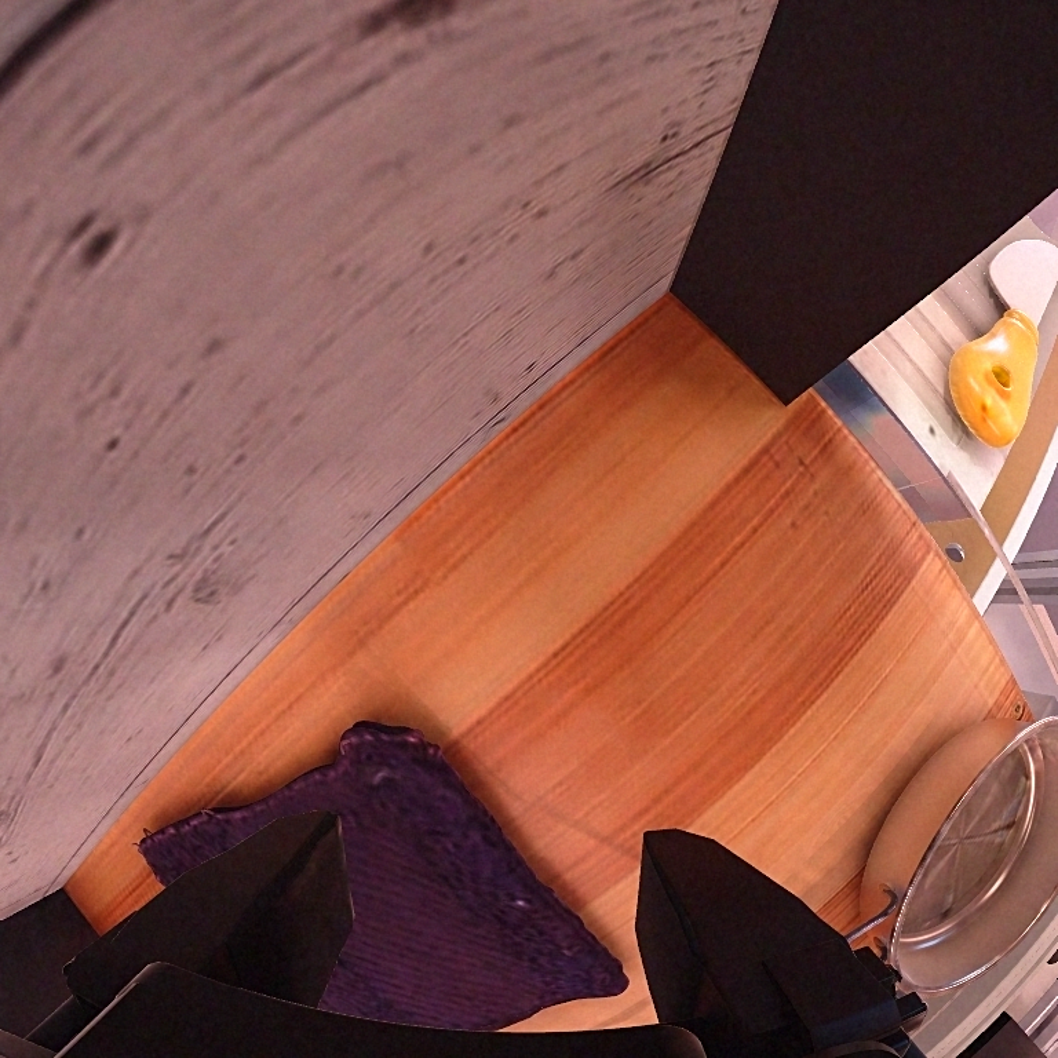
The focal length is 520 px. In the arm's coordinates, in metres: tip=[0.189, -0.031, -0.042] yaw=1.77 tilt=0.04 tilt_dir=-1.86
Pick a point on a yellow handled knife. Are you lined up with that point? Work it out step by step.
Yellow handled knife: pixel (1003, 402)
Spot straight below the gripper: (510, 794)
Error right in the image ~ 0.125 m
Error up in the image ~ 0.094 m
Image right, in the arm's axes = (cos(yaw), sin(yaw)) = (cos(1.77), sin(1.77)) = (-0.198, 0.980)
Image up, in the arm's axes = (-sin(yaw), cos(yaw)) = (-0.980, -0.198)
Move = error right * image right + error up * image up = 0.125 * (-0.198, 0.980) + 0.094 * (-0.980, -0.198) = (-0.117, 0.104) m
Target = tip + move = (0.189, -0.031) + (-0.117, 0.104) = (0.072, 0.073) m
Length of the move = sqrt((-0.117)**2 + 0.104**2) = 0.157 m
Lined up (within 0.02 m)? 0.157 >= 0.02, so no
